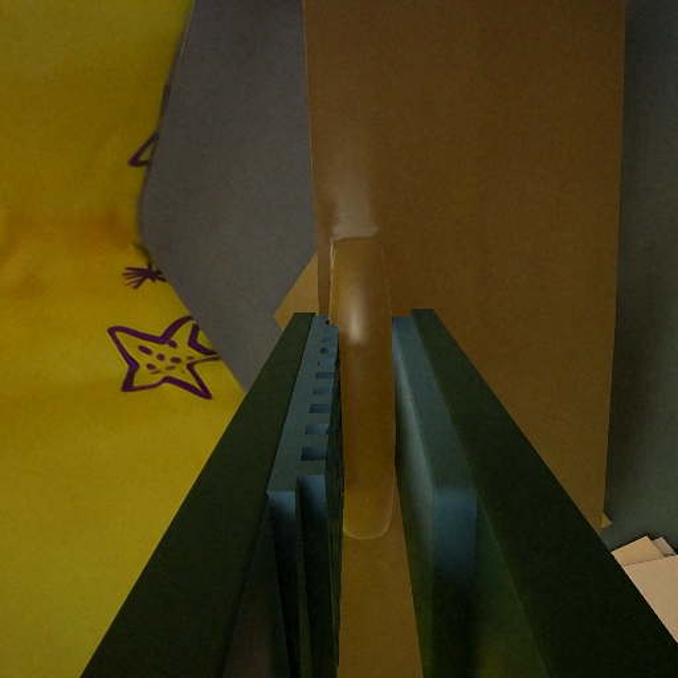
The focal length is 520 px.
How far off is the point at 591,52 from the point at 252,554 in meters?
0.149

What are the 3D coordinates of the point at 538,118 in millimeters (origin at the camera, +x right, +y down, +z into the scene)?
(45, -50, 117)

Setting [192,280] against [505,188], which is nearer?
[505,188]

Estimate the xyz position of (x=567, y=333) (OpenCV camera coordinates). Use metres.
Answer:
(0.060, -0.002, 0.137)

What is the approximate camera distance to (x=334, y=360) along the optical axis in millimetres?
61

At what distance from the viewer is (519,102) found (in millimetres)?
111

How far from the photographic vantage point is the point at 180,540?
0.032 meters

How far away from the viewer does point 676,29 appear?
0.195 metres

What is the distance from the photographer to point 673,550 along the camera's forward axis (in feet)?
0.721

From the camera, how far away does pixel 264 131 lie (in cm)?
35.8

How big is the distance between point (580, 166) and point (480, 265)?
5.3 cm

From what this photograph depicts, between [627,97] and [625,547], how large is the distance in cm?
19.2

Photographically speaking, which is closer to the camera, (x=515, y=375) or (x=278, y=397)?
(x=278, y=397)

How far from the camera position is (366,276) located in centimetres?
7.4

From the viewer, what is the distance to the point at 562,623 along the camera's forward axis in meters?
0.025

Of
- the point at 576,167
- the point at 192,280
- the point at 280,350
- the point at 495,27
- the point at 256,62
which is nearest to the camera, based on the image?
the point at 280,350

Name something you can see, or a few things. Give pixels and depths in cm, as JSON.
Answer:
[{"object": "peach envelope", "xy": [628, 556], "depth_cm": 23.1}]
